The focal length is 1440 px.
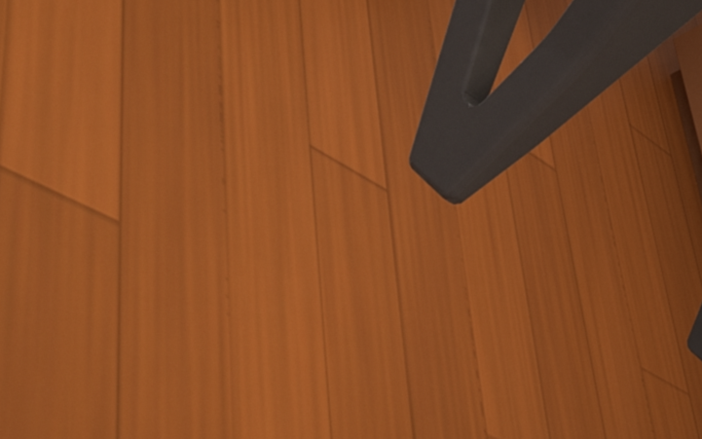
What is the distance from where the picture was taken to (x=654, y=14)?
0.215 m

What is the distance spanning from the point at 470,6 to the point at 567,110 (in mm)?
29

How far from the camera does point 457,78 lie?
0.791 ft

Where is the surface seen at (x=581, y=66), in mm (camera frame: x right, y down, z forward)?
(35, -23, 220)

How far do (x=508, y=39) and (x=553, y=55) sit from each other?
2.1 centimetres

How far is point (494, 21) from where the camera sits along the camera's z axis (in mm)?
241

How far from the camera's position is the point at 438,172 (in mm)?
239

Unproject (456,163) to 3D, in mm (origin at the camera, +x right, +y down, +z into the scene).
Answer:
(17, -9, 236)

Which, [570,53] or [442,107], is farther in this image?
[442,107]

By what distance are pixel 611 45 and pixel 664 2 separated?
0.010 metres

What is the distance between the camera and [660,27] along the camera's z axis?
0.712 feet

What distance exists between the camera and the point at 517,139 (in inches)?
9.01

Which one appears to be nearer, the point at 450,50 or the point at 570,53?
the point at 570,53

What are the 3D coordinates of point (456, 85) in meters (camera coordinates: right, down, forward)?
(0.018, -0.023, 0.241)

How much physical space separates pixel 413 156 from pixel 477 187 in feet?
0.049

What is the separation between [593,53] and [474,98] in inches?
1.11

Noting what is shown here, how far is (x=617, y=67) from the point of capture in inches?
8.72

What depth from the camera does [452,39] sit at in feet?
0.803

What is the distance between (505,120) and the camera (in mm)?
229

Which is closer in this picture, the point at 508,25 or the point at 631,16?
the point at 631,16
